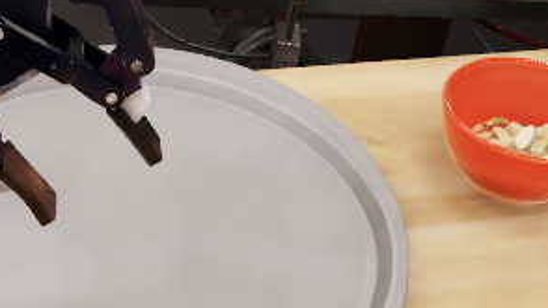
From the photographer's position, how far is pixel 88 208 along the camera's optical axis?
2.111 ft

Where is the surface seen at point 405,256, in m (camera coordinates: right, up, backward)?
(0.075, -0.059, -0.631)

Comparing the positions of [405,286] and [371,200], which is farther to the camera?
[371,200]

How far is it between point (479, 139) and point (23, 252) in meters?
0.27

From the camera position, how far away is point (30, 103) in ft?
2.35

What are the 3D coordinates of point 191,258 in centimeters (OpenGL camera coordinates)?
(-4.7, -6.0, -62.1)

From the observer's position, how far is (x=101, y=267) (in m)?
0.60

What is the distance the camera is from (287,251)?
63.6 centimetres

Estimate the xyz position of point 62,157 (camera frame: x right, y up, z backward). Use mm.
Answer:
(-133, -2, -677)

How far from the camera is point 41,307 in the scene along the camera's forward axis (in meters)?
0.57

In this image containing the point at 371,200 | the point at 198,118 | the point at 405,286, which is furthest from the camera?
the point at 198,118

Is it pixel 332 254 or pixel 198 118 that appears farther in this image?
pixel 198 118

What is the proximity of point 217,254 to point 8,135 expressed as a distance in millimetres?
166

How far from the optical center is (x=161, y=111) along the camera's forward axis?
0.73 meters

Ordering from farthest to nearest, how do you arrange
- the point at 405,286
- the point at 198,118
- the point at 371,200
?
the point at 198,118 → the point at 371,200 → the point at 405,286

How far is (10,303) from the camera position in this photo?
1.884 feet

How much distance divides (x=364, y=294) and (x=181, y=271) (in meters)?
0.10

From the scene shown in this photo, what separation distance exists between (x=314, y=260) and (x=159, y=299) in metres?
0.10

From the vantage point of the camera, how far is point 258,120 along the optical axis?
2.404 ft

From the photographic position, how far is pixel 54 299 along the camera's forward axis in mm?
581

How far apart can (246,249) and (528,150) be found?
20.1cm

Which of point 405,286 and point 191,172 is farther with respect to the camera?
point 191,172

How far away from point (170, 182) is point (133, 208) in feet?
0.11
